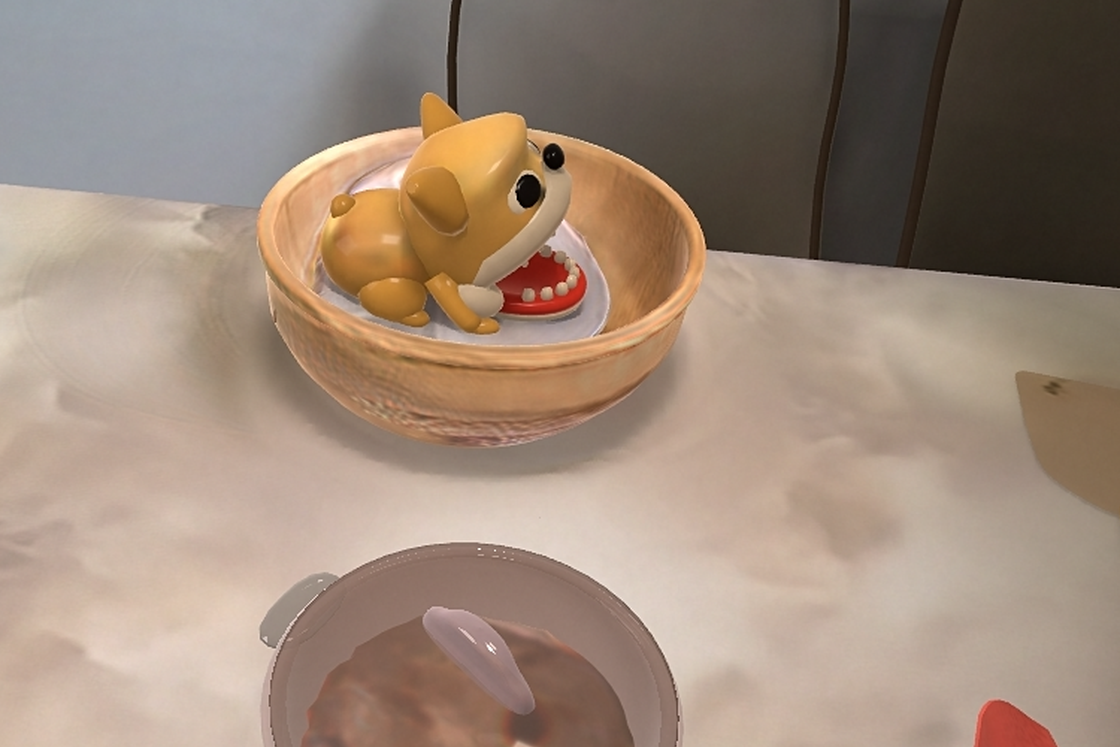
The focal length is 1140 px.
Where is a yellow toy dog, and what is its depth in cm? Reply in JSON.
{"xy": [392, 239], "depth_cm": 63.8}
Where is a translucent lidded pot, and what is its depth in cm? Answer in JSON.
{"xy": [432, 722], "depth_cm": 40.1}
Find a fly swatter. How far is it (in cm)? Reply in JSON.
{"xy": [1096, 431], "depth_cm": 67.7}
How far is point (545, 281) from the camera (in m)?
0.681
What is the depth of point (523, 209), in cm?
61.6
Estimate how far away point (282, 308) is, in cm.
61.1
